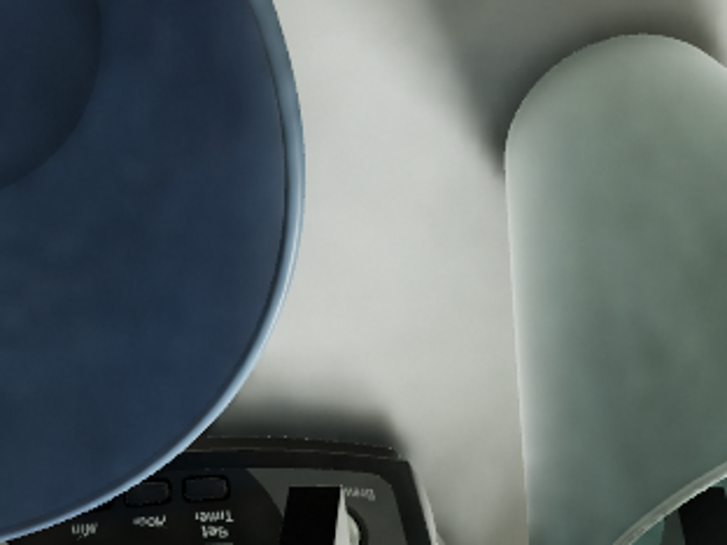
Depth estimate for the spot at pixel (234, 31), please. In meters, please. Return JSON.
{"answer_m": 0.175}
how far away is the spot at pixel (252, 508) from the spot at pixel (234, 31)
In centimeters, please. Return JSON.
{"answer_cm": 13.0}
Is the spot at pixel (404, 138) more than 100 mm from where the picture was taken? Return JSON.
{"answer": true}
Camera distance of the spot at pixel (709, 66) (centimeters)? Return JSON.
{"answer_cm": 18.8}
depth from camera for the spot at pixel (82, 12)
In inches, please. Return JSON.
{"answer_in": 7.7}
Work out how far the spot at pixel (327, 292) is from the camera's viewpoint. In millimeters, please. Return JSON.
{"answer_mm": 243}
